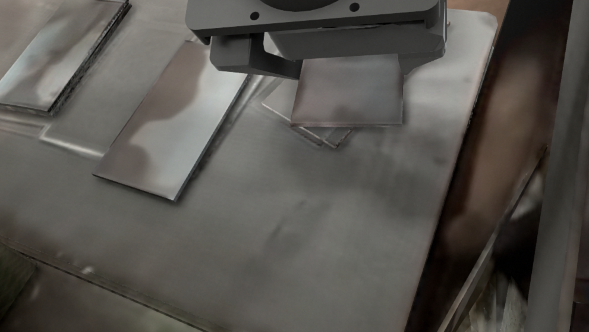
Question: What's the front-to-back distance from the surface at 376,254 to the surface at 70,83, relative to the camera? I need it in inches. Round it. Return JSON.
Answer: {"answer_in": 5}

Question: The surface at 562,238 — depth? I need it in inches. Round it. Return JSON.
Answer: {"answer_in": 6}

Question: depth of the loose metal plate near 156,167
I need it in inches. Round it. Return JSON.
Answer: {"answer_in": 12}

Question: Between the surface at 419,126 and the surface at 430,247, which is at greater depth? Return JSON.
Answer: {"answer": "surface at 419,126"}

Question: camera to the surface at 583,66 distance pls
I need it in inches. Round it. Return JSON.
Answer: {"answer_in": 7}

Question: At what distance from the camera does the surface at 394,26 appear? I need it in inches. Round it. Return JSON.
Answer: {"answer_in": 8}

